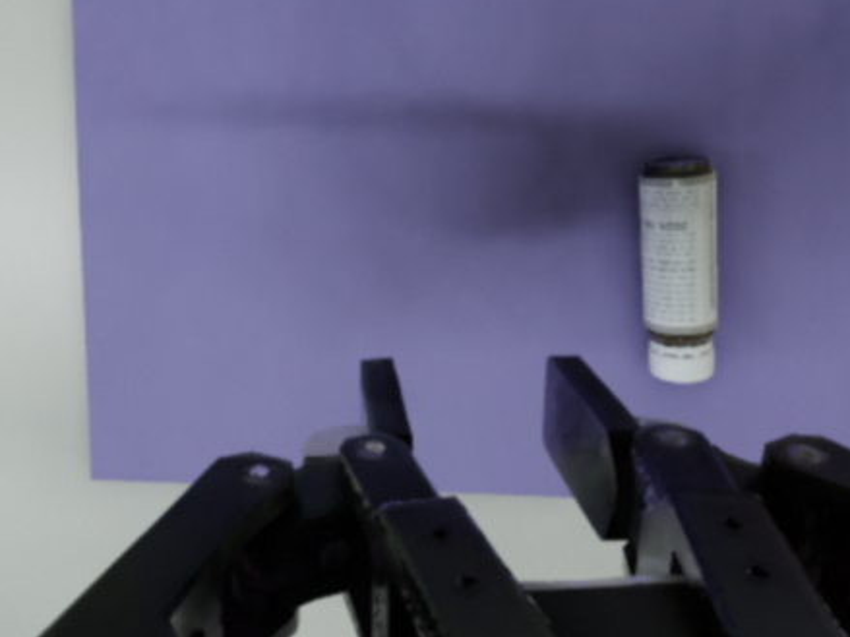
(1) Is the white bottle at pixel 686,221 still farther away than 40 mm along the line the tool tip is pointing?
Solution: Yes
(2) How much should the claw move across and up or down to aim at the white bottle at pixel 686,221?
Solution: Right: 91 mm and up: 18 mm
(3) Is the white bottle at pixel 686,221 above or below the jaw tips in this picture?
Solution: Above
